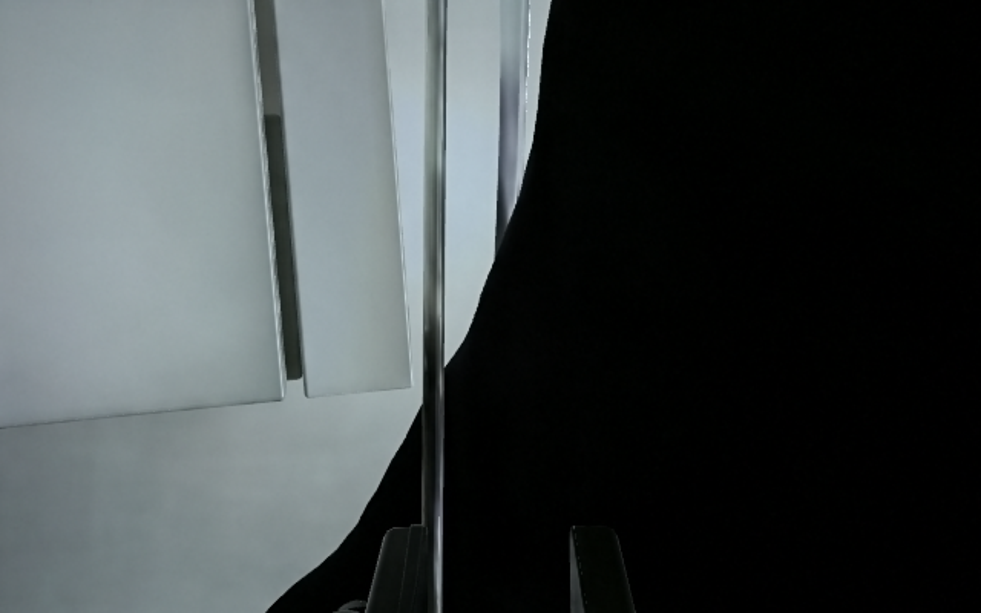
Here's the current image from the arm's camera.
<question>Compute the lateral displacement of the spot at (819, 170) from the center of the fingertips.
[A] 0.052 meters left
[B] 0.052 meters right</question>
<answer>B</answer>
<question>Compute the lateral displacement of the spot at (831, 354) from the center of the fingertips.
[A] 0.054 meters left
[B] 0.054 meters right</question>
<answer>B</answer>
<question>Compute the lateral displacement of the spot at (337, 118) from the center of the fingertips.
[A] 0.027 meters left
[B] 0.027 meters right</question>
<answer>A</answer>
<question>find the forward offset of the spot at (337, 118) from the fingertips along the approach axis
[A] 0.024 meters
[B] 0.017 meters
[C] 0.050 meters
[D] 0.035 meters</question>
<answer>D</answer>
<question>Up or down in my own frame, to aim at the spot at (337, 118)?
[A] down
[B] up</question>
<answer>B</answer>
